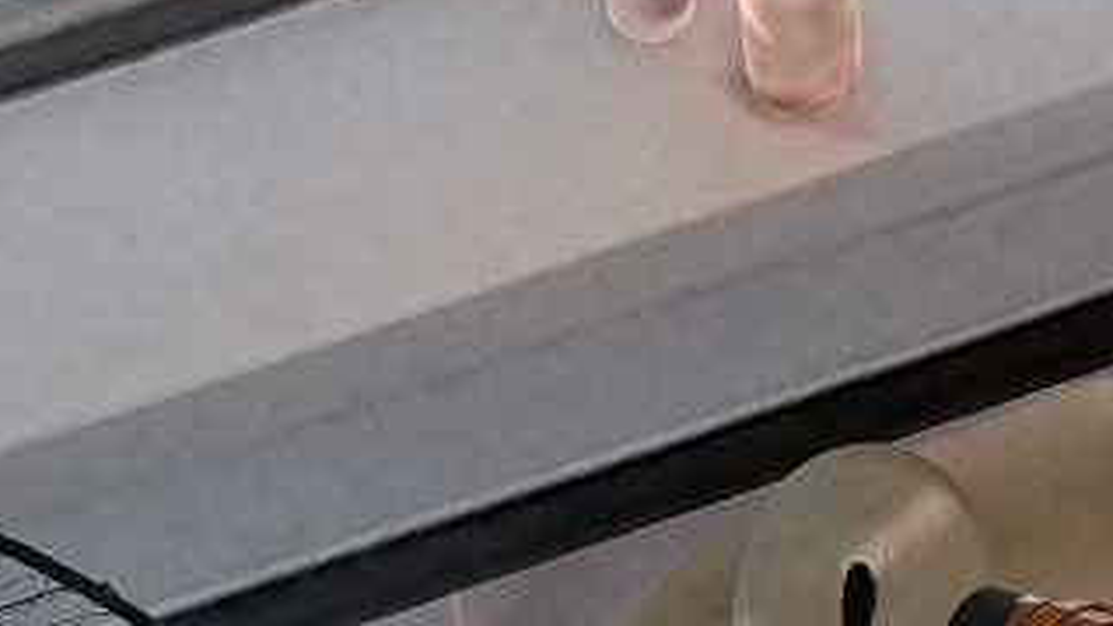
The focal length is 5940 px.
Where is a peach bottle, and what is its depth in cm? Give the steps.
Pixel: (789, 19)
Opposite edges: (738, 6), (861, 6)
Span in the image = 861 - 738 = 123 px
Physical span ≈ 8.8 cm
Distance from the camera = focal length × physical span / span in the image = 5940 × 8.8 / 123 = 425.0 cm
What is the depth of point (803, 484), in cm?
394.2
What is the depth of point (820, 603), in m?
3.90
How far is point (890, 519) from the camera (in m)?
3.93
